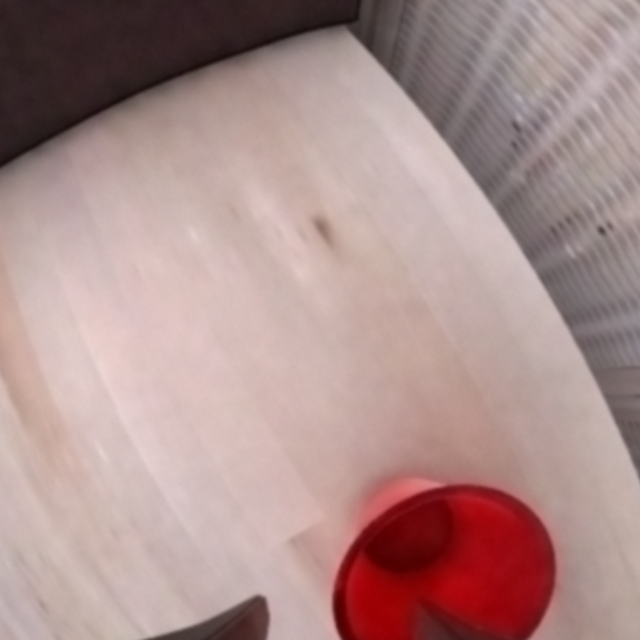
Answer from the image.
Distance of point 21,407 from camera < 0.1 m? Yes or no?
no
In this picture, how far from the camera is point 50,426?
0.203 m
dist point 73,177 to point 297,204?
0.141 m
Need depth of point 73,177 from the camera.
0.228 m
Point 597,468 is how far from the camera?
0.198 m
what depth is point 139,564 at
0.190 m
